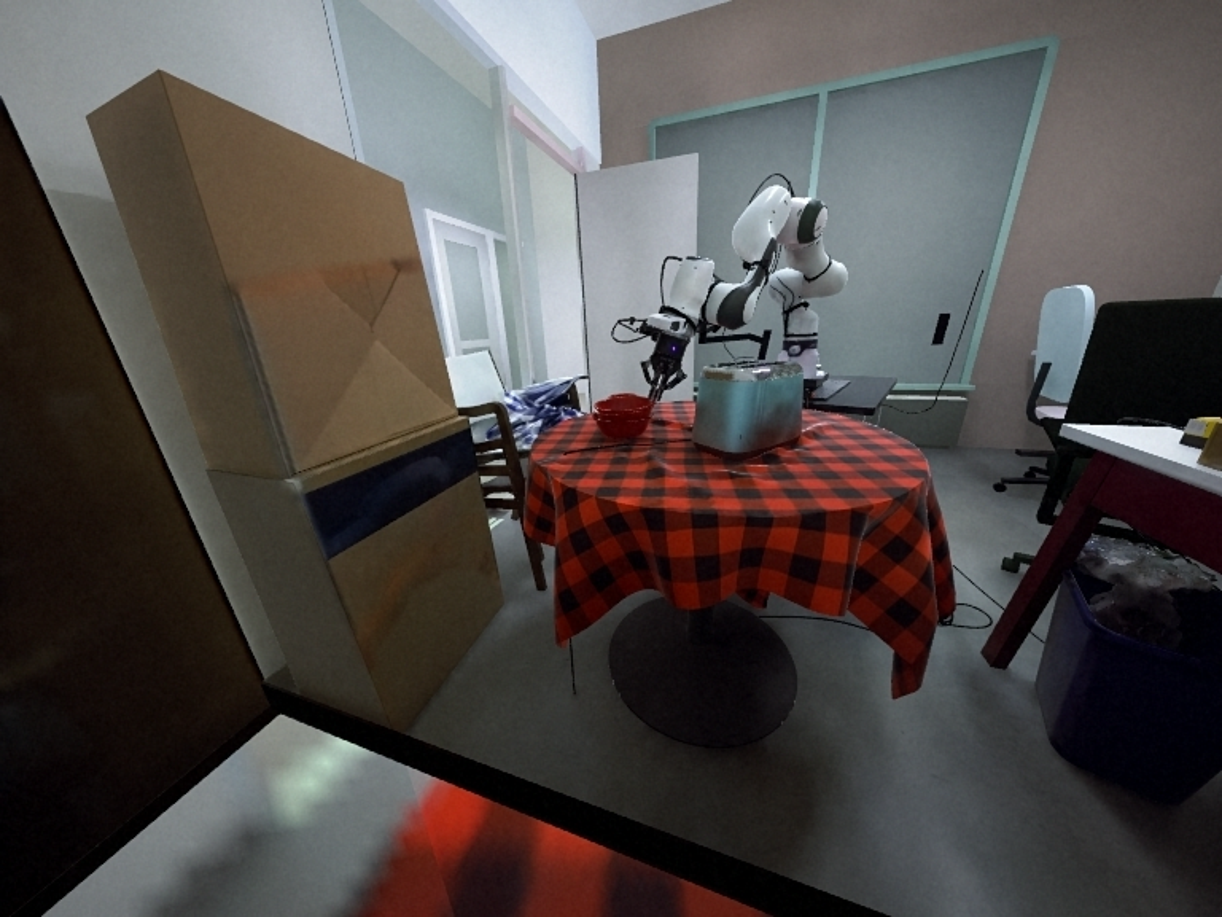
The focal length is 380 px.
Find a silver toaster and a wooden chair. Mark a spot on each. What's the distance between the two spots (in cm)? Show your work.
Silver toaster: at (754, 416), depth ≈ 76.8 cm
Wooden chair: at (516, 515), depth ≈ 215.9 cm
Offset in the image plane ≈ 91.8 cm
Depth offset = 215.9 - 76.8 = 139.1 cm
Total distance = √(offset in the image plane² + depth offset²) = √(91.8² + 139.1²) = 166.7 cm
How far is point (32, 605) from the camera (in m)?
0.74
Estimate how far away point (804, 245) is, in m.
1.18
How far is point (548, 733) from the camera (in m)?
1.03
